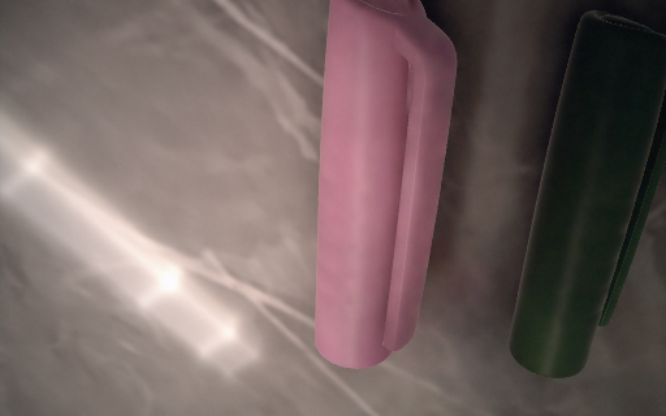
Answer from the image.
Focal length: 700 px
What is the true 3D distance from the pink pen cap at (370, 272) to the spot at (27, 291), in centimeters? Tell me briefly.
Estimated: 5.8 centimeters.
How far back from the lens is the spot at (258, 267), in centimeters? Tell me briefly.
Roughly 11.6 centimeters from the viewpoint.
Range to the green pen cap at (619, 105), in centimeters? Tell me briefly.
It's about 9.0 centimeters away.
How much distance separates the camera from the pink pen cap at (370, 272), in centimeters? Tell me briefly.
10.1 centimeters from the camera.
what's the real distance the spot at (509, 21) to the spot at (117, 251)
(Unit: centimeters) Tell me briefly.
About 6.9 centimeters.
Depth estimate for the spot at (221, 64), please. (Unit: centimeters) Tell me briefly.
9.7 centimeters from the camera.
I'd like the distance from the camera to the spot at (47, 111). (Unit: centimeters) Tell me briefly.
I'd estimate 10.0 centimeters.
